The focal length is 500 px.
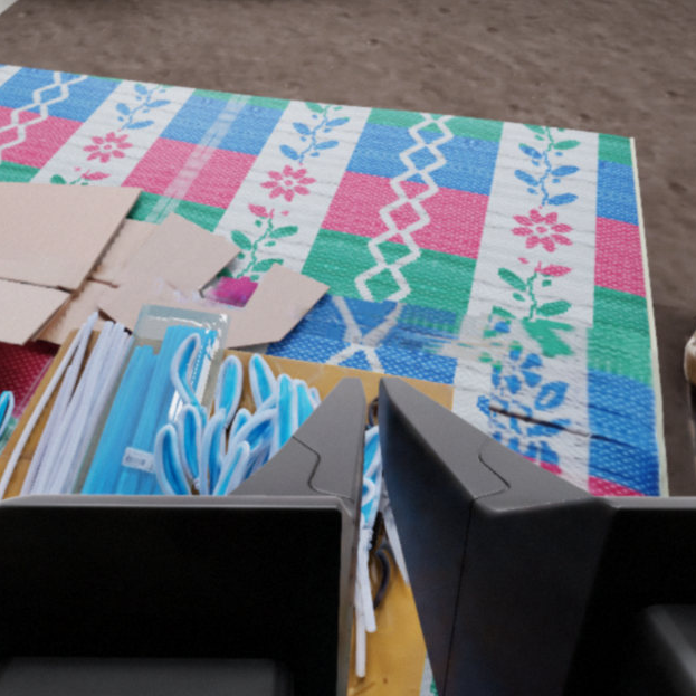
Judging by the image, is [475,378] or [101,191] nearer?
[475,378]

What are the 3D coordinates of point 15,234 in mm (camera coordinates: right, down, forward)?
(-643, -220, 927)

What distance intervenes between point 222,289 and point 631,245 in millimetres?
748

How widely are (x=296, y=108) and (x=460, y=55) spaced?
0.84 metres

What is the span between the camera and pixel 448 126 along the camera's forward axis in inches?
44.36

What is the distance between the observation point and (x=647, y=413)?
772mm

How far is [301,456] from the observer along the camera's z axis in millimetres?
69

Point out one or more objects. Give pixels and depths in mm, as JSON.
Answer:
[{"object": "long white stick", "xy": [95, 379], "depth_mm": 486}]

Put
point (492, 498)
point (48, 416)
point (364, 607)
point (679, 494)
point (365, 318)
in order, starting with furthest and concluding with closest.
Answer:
point (679, 494)
point (365, 318)
point (48, 416)
point (364, 607)
point (492, 498)

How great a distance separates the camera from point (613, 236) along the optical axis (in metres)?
0.96

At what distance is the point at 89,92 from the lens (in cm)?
121.1

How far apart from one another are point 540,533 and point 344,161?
110.7 centimetres

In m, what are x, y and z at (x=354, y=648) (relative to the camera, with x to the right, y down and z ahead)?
(0.004, 0.225, 0.388)

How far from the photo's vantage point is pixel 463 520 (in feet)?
0.21

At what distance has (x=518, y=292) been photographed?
0.88 m

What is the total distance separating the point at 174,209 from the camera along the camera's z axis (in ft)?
3.27

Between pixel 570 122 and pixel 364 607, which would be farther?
pixel 570 122

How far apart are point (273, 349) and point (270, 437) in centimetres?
43.6
